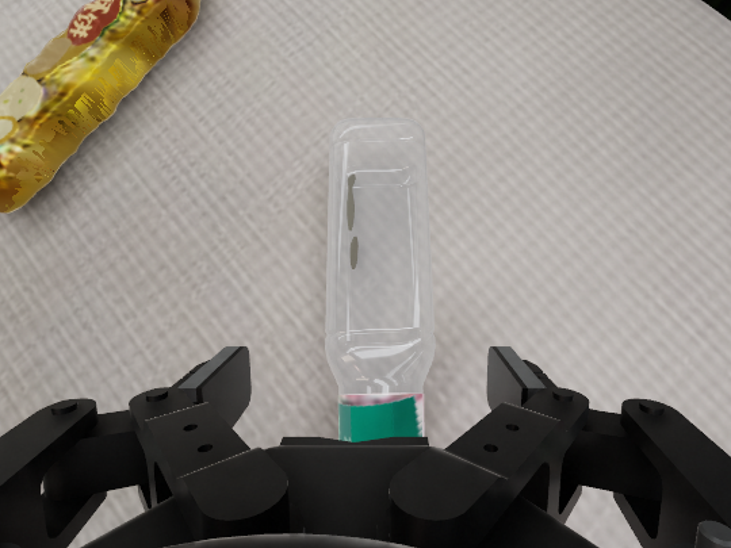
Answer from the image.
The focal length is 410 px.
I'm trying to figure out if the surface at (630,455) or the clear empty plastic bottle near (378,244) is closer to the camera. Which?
Pretty sure it's the surface at (630,455).
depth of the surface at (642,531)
About 8.3 cm from the camera.
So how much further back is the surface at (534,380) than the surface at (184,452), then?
The surface at (534,380) is 3.9 cm farther back.
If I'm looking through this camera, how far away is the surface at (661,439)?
The surface at (661,439) sits about 8.1 cm away.
